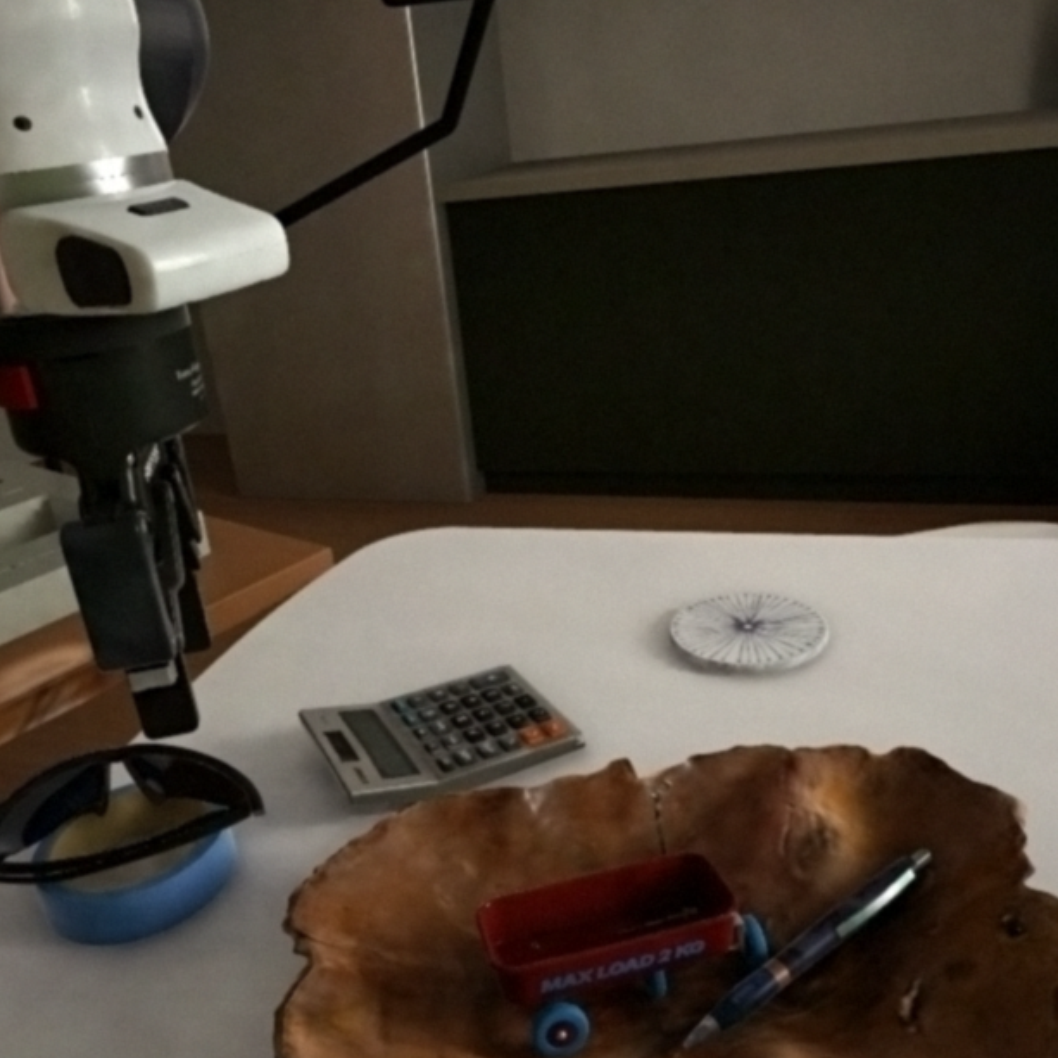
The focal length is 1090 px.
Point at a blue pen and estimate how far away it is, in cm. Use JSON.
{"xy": [841, 927], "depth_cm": 43.2}
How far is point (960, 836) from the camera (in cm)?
46.4
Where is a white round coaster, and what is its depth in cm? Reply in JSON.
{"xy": [732, 644], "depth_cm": 70.0}
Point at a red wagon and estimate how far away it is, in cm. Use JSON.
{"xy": [537, 946], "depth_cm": 43.5}
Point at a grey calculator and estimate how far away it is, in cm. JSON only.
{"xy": [484, 720], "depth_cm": 63.4}
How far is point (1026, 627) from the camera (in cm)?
70.0
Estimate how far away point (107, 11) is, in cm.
36.6
